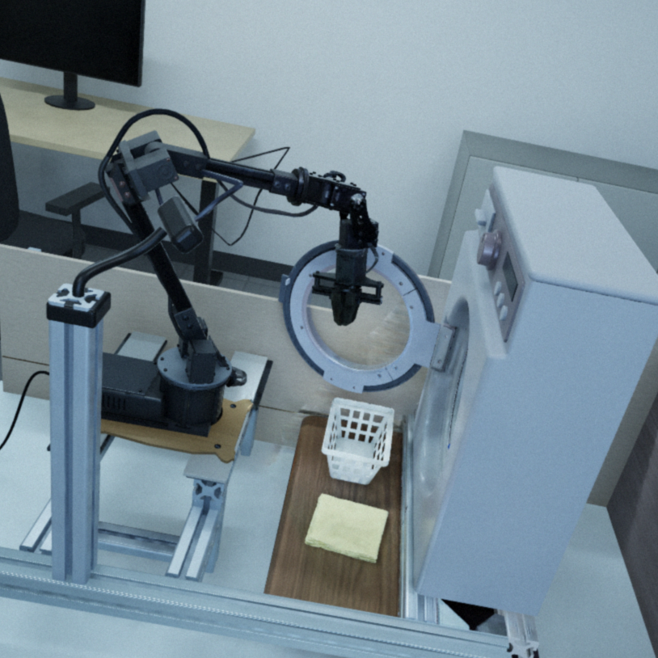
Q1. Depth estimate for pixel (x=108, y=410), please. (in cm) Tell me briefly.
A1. Around 104 centimetres.

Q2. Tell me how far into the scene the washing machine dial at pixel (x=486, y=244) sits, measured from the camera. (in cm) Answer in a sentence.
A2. The washing machine dial at pixel (x=486, y=244) sits about 91 centimetres away.

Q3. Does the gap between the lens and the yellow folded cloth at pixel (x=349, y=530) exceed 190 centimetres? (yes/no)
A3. no

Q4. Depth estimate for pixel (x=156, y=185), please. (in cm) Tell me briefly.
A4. 86 centimetres from the camera.

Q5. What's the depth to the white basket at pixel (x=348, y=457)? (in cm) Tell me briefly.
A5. About 113 centimetres.

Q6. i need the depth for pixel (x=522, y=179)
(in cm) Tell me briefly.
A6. 103 centimetres from the camera.

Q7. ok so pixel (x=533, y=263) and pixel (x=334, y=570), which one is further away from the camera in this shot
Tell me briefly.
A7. pixel (x=334, y=570)

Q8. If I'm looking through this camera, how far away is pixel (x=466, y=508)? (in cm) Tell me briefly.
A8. Roughly 87 centimetres from the viewpoint.

